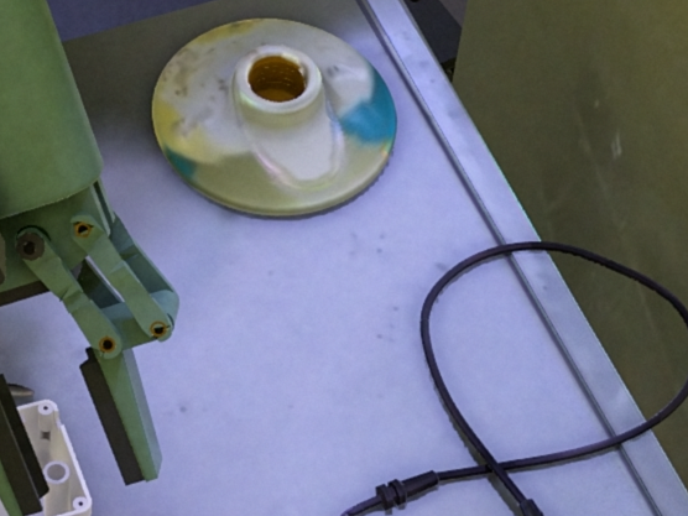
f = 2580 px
Operator: Estimate the cream lamp holder at [285, 100]'s real width, not how big it looks in the image. [meters] Round it.
Robot: 0.1 m.
